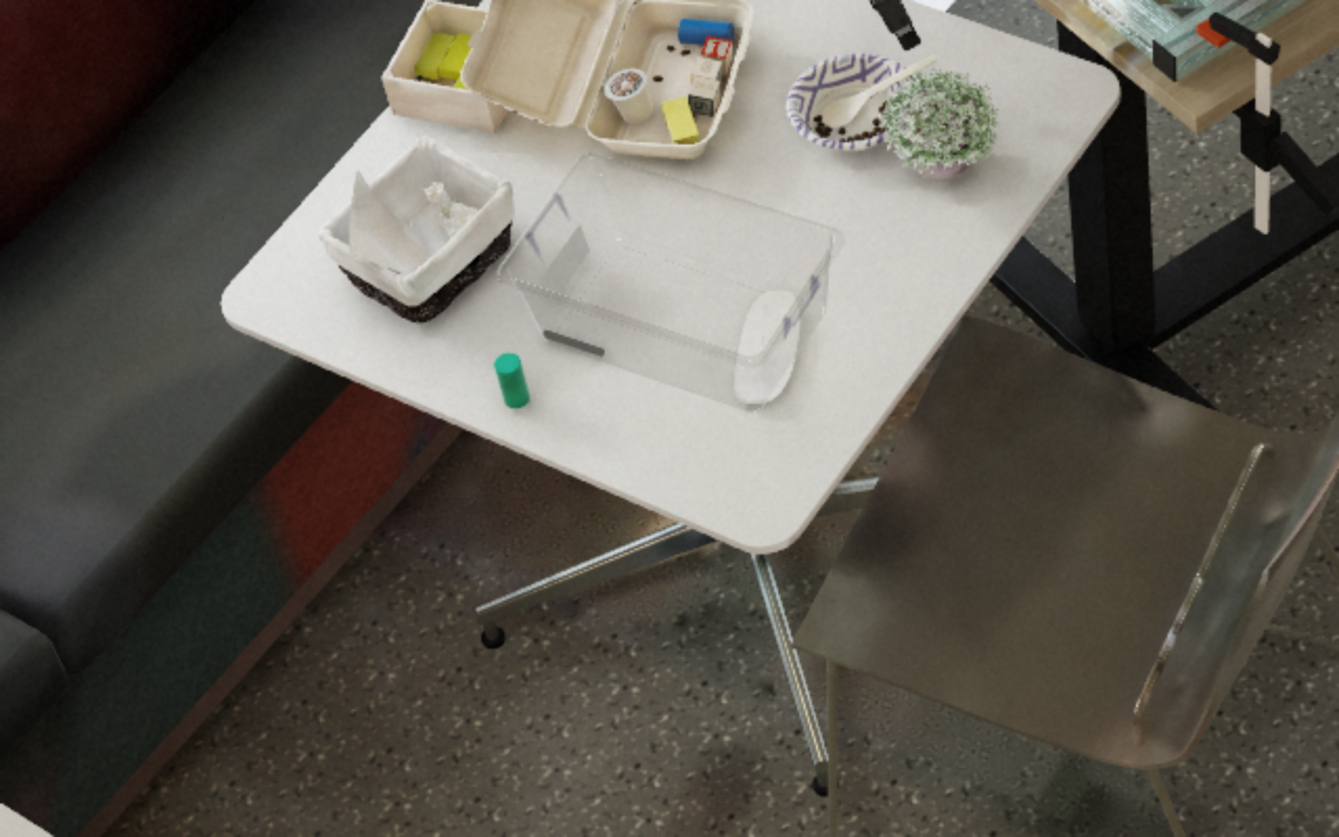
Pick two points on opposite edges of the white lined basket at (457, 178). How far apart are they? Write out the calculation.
Actual size ~ 16.0 cm
Opposite edges: (378, 175), (474, 281)
Size in the image = sqrt((474 - 378)**2 + (281 - 175)**2) = 143 px
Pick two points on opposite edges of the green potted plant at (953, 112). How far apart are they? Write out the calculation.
Actual size ~ 12.2 cm
Opposite edges: (897, 153), (987, 88)
Size in the image = sqrt((987 - 897)**2 + (153 - 88)**2) = 111 px
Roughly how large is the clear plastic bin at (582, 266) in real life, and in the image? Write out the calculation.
Actual size ~ 33.0 cm
Opposite edges: (523, 236), (815, 327)
Size in the image = sqrt((815 - 523)**2 + (327 - 236)**2) = 306 px
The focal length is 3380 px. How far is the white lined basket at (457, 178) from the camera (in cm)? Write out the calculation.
Depth = focal length * actual size / size in the image = 3380 * 16.0 / 143 = 378.2 cm
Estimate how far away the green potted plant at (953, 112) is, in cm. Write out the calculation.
Depth = focal length * actual size / size in the image = 3380 * 12.2 / 111 = 371.5 cm
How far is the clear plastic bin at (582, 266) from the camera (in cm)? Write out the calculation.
Depth = focal length * actual size / size in the image = 3380 * 33.0 / 306 = 364.5 cm
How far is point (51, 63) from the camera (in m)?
4.227
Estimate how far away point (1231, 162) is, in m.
4.699
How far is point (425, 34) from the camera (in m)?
3.982
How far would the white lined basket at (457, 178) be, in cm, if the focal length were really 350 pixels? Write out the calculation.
Depth = focal length * actual size / size in the image = 350 * 16.0 / 143 = 39.2 cm
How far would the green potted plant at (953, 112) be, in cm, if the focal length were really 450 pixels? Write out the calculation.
Depth = focal length * actual size / size in the image = 450 * 12.2 / 111 = 49.5 cm
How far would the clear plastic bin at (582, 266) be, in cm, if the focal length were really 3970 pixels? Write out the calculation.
Depth = focal length * actual size / size in the image = 3970 * 33.0 / 306 = 428.1 cm
